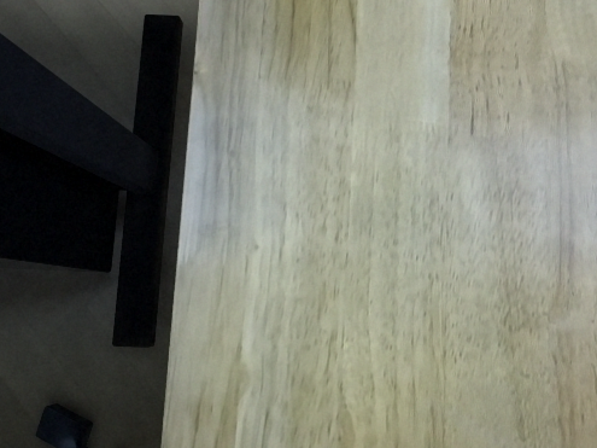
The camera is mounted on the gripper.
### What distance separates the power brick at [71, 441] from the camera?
It's roughly 87.6 cm from the lens.

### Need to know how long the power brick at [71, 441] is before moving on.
My estimate is 8.6 cm.

